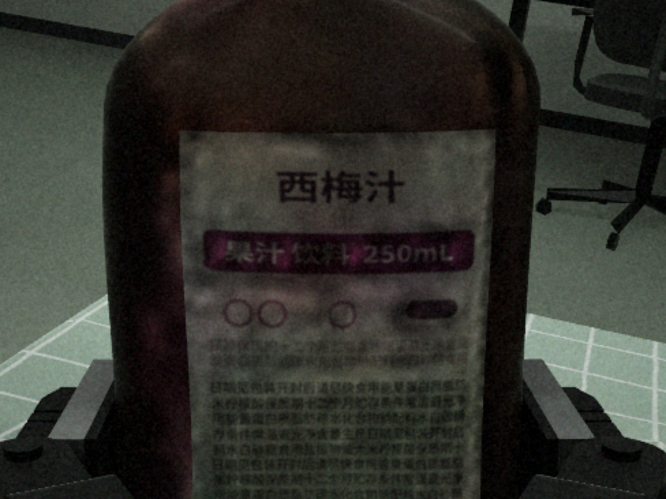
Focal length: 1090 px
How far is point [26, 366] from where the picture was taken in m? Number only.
0.535
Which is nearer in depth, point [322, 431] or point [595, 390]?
point [322, 431]
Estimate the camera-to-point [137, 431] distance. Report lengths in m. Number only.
0.156
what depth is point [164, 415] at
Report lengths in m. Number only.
0.153
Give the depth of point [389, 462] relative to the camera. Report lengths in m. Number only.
0.154
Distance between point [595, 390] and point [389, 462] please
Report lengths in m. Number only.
0.470
